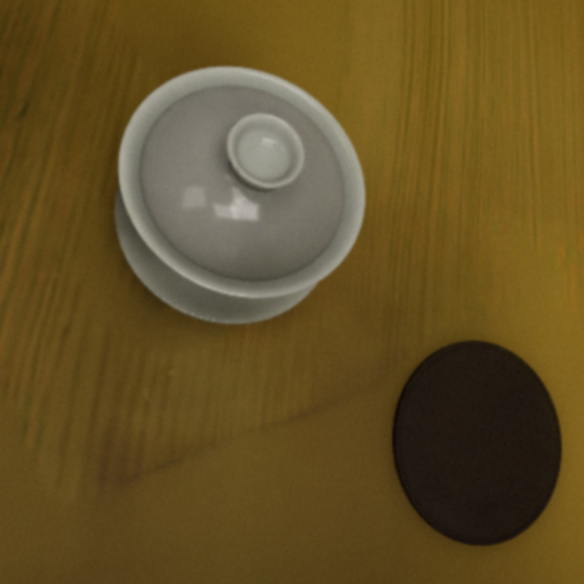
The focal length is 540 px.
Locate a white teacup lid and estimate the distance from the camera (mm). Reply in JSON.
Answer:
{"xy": [254, 168], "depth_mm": 180}

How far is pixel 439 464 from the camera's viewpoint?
9.90 inches

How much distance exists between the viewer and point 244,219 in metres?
0.185

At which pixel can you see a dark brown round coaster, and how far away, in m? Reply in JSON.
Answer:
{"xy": [495, 449], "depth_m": 0.261}

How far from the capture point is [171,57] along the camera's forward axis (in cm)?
26.5

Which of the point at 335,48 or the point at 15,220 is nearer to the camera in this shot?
the point at 15,220

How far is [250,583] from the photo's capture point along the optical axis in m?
0.224

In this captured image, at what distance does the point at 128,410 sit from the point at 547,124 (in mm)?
288

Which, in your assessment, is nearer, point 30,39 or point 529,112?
point 30,39

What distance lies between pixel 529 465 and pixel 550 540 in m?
0.040

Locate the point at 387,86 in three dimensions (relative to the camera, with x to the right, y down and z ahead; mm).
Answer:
(53, -113, 295)

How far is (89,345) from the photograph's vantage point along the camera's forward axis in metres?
0.229

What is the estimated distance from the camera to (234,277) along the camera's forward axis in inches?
7.56

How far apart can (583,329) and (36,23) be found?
0.314 m

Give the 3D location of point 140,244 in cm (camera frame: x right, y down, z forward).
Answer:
(-5.9, -1.9, 22.7)

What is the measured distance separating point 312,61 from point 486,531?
25.3 centimetres

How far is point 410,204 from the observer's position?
0.928 ft

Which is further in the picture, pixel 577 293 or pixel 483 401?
pixel 577 293

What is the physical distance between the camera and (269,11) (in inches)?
11.22
